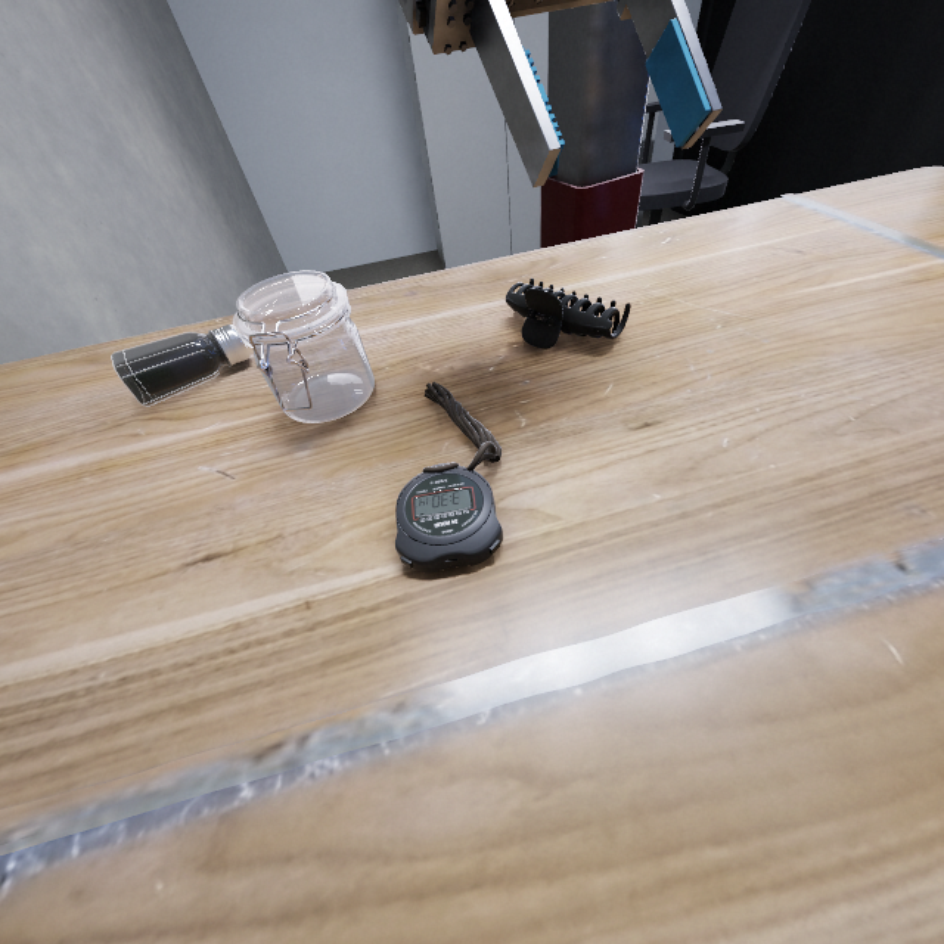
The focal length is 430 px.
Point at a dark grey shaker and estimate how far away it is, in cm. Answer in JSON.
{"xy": [152, 372], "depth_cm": 36.0}
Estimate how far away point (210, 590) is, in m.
0.242
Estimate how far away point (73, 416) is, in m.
0.385
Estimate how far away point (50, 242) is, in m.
0.969
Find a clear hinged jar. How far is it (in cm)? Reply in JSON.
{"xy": [285, 310], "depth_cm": 27.3}
